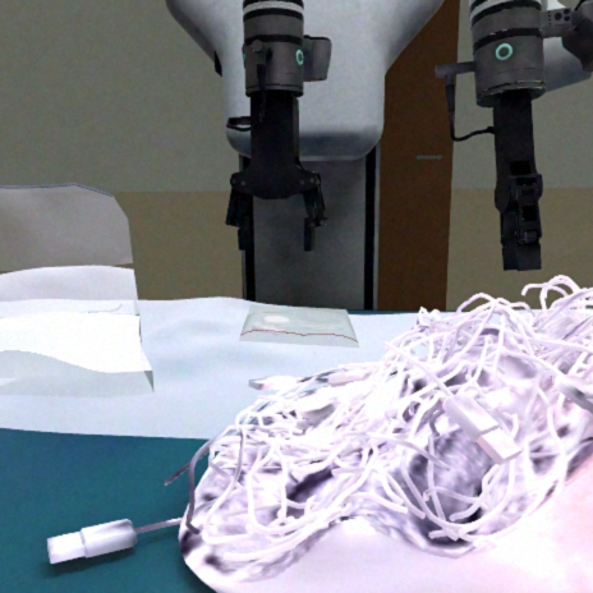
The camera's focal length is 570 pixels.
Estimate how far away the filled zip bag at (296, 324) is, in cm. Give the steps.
Actual size ~ 11.0 cm
Opposite edges: (244, 322), (353, 328)
Size in the image = sqrt((353 - 244)**2 + (328 - 322)**2) = 109 px
Distance from the camera = focal length * actual size / size in the image = 570 * 11.0 / 109 = 57.5 cm
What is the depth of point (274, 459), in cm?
30.7
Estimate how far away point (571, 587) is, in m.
0.18
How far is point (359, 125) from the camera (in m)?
0.71
